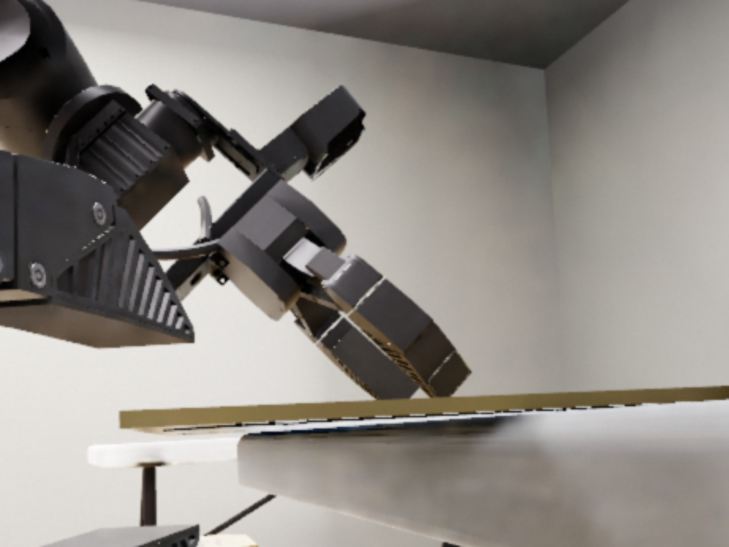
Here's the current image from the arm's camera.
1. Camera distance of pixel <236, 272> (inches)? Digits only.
19
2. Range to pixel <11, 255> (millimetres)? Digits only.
135
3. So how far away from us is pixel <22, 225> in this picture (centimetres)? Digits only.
14
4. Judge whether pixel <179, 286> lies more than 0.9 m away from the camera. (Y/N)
N
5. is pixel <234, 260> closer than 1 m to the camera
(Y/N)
Y
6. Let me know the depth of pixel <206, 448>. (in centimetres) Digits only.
145
